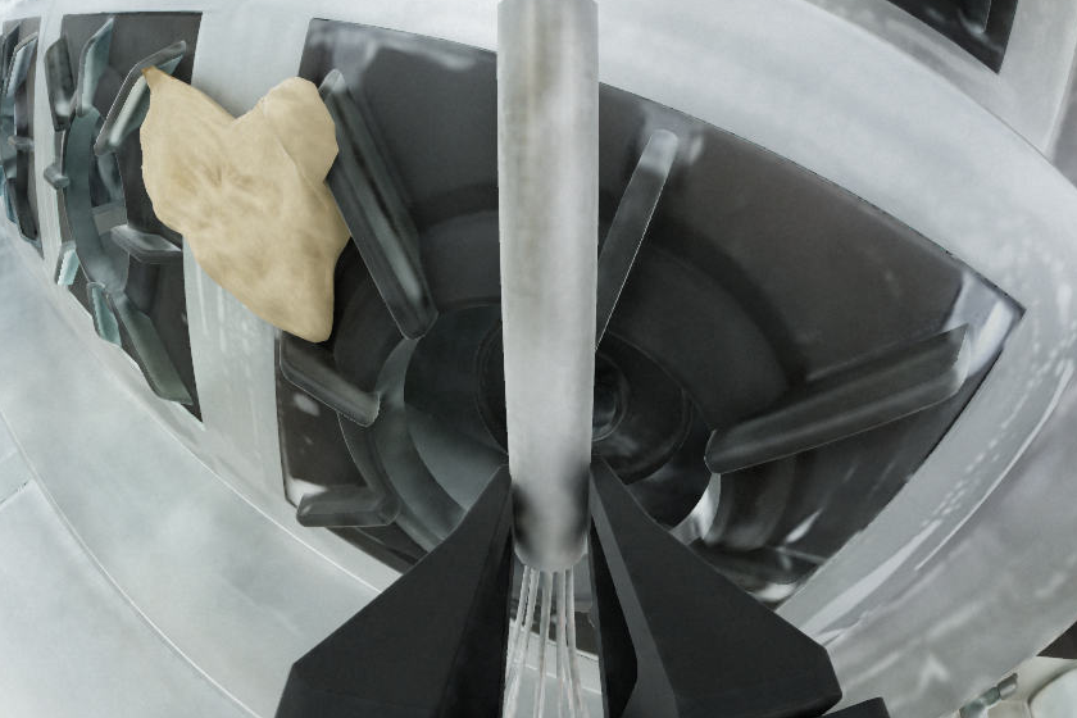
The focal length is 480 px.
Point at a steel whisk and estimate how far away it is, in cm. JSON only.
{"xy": [546, 180], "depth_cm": 7.7}
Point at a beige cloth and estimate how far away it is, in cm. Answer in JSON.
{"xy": [282, 219], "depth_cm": 16.9}
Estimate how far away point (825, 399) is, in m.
0.140
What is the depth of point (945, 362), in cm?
11.9
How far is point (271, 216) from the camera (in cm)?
17.1
